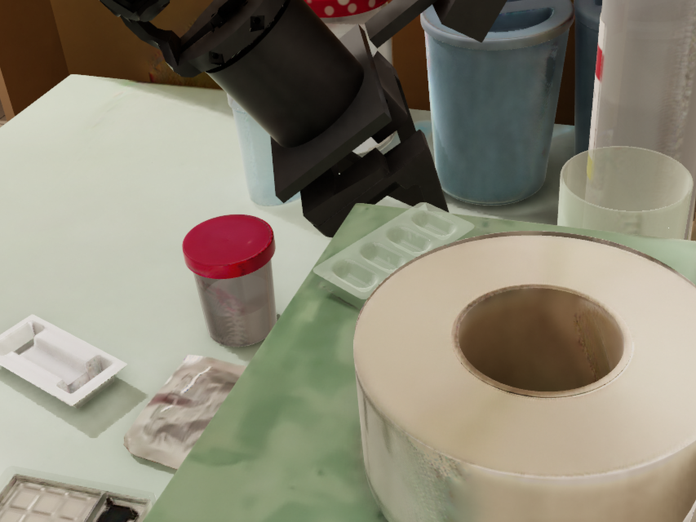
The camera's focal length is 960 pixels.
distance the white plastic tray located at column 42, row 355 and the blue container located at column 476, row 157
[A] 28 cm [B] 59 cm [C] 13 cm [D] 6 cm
[A] 28 cm
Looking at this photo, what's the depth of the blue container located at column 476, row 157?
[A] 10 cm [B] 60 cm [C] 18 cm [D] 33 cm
[B] 60 cm
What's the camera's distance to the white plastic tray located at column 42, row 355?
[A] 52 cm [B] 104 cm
[A] 52 cm
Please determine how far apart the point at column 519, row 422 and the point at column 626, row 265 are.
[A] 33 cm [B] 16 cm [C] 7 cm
[C] 7 cm
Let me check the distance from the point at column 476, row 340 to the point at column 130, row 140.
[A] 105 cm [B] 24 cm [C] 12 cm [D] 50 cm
[D] 50 cm
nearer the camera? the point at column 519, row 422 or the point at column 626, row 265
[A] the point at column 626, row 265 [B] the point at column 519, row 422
[B] the point at column 519, row 422
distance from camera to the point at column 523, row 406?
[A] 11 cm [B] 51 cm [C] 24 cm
[C] 24 cm
